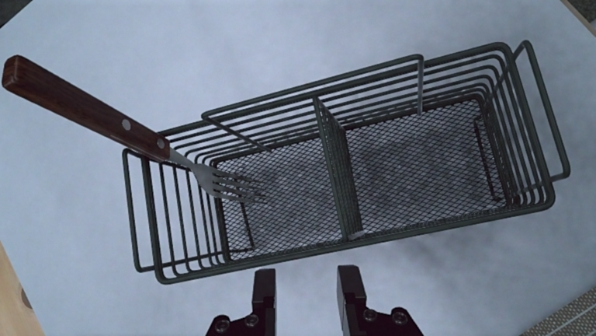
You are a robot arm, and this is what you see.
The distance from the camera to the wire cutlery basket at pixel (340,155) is twenty-eight centimetres.
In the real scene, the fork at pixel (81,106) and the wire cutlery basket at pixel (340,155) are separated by fifteen centimetres, point to point.
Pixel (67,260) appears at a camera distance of forty-one centimetres.
